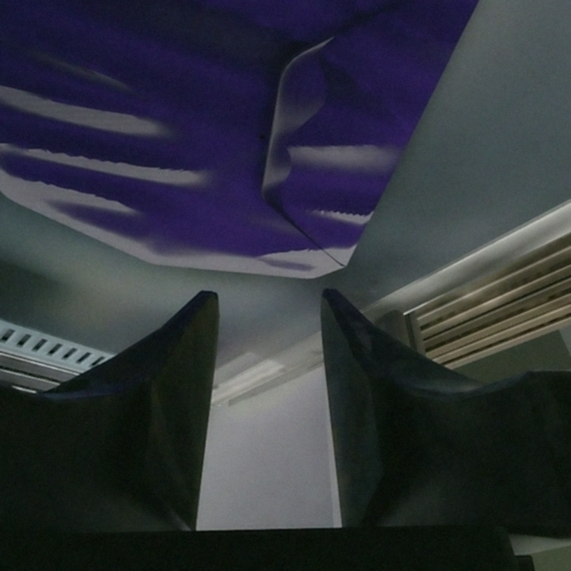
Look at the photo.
How far does the hand have to reach forward to get level with the surface at [102, 158]? Measure in millimetres. Reply in plain English.

About 70 millimetres along the axis.

How far left or right of the fingertips is the surface at [234, 302]? Measure in millimetres. Reply in plain English.

Probably 26 millimetres left.

Along the direction of approach, how far does the surface at [234, 302] lie ahead of the tips? Measure in millimetres. Reply in plain English.

The surface at [234, 302] is 78 millimetres ahead.

Please say whether the surface at [531, 76] lies to the right of the robot's hand. True or false?

true

